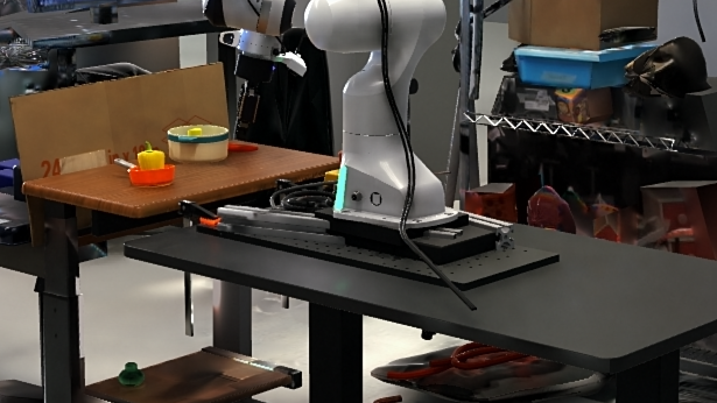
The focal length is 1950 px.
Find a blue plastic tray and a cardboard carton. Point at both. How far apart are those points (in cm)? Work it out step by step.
Blue plastic tray: at (541, 62), depth ≈ 420.4 cm
Cardboard carton: at (543, 13), depth ≈ 425.2 cm
Offset across the image ≈ 10.7 cm
Depth offset = 425.2 − 420.4 = 4.8 cm
Straight-line distance = √(offset across the image² + depth offset²) = √(10.7² + 4.8²) = 11.7 cm
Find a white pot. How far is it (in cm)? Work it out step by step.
Pixel: (209, 141)
Edges: (169, 143), (228, 143)
Size in pixels = 228 − 169 = 59 px
Actual size ≈ 11.9 cm
Distance from the camera = focal length × actual size ÷ size in pixels = 1950 × 11.9 ÷ 59 = 393.3 cm
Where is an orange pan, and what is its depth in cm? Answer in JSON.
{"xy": [136, 174], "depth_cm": 366.7}
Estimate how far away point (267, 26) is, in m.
3.823
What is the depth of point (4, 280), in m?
5.387
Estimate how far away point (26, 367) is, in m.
4.592
